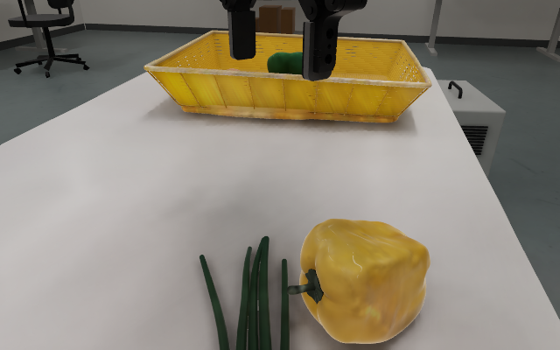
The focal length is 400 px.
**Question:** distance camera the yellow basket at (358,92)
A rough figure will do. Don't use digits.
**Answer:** twenty-two inches

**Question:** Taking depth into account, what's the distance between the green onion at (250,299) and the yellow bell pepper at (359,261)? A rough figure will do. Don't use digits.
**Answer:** three inches

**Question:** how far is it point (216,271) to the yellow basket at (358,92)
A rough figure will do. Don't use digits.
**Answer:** fourteen inches

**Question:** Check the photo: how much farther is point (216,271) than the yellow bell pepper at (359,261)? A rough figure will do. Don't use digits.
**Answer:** four inches

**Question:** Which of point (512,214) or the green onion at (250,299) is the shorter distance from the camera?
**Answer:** the green onion at (250,299)

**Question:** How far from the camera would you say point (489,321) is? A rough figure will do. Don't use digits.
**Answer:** eleven inches

